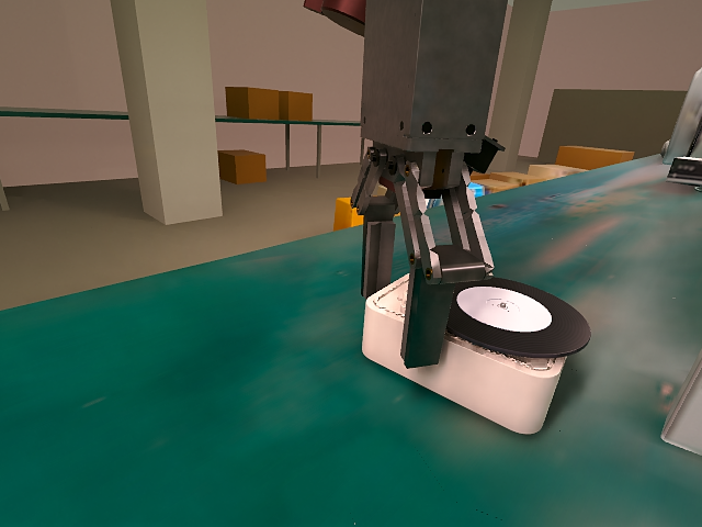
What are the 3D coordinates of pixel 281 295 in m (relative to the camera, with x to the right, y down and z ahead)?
(-0.066, 0.031, 0.350)

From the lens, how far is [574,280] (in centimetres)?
42.5

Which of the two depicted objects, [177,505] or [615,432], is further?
[615,432]

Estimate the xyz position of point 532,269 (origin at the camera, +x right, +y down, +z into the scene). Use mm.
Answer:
(222, 8, 449)

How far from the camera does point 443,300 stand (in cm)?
19.9

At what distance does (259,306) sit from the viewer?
329 mm

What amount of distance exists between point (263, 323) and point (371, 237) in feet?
0.38

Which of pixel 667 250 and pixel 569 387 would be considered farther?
pixel 667 250

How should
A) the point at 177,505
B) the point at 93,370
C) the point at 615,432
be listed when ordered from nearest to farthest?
the point at 177,505 < the point at 615,432 < the point at 93,370

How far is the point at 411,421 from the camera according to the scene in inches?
8.52

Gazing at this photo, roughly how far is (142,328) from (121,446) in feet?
0.38

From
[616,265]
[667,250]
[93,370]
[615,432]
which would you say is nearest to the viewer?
[615,432]

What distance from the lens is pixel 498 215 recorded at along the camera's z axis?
691 millimetres

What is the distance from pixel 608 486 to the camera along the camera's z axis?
0.600ft

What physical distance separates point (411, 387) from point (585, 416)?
0.11 m

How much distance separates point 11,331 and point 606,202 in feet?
3.50

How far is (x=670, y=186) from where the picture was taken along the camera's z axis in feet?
3.98

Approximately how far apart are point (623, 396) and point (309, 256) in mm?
322

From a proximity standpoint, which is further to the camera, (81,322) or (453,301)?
(81,322)

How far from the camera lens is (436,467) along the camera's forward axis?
0.620 feet

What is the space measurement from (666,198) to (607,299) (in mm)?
865

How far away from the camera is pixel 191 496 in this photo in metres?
0.17

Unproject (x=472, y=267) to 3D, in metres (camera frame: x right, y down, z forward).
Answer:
(0.056, 0.002, 0.170)
